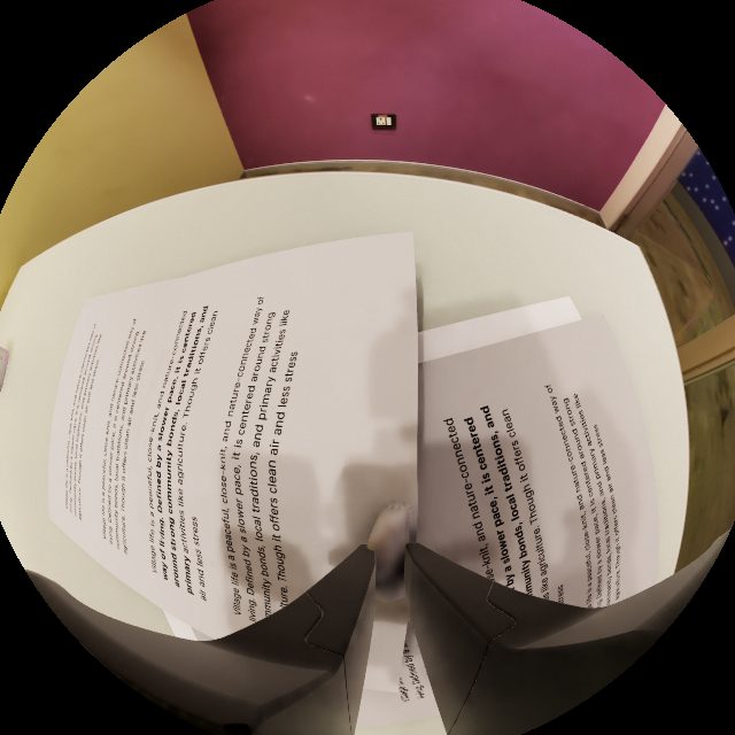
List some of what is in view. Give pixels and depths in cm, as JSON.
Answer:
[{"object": "white sheet", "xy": [442, 340], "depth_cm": 13.2}]

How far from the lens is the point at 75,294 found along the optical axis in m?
0.167

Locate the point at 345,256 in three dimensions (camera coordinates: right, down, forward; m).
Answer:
(-0.010, -0.052, 0.121)

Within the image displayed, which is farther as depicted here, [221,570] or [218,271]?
[218,271]

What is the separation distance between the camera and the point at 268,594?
8.1cm

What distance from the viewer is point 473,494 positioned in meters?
0.106

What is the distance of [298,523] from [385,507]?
3.4 centimetres

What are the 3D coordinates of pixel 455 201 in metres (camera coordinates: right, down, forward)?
(0.065, -0.122, 0.169)

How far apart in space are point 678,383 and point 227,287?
1.098ft

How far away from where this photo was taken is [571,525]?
96 mm

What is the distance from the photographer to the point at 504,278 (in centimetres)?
14.6

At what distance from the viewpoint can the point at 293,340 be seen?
11.1cm

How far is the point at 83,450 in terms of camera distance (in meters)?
0.114

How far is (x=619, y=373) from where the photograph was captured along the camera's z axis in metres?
0.119

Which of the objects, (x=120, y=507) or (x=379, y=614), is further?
(x=120, y=507)

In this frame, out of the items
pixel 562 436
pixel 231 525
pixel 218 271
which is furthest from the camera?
pixel 218 271

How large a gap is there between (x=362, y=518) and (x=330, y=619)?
4.9cm

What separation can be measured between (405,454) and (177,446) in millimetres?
105
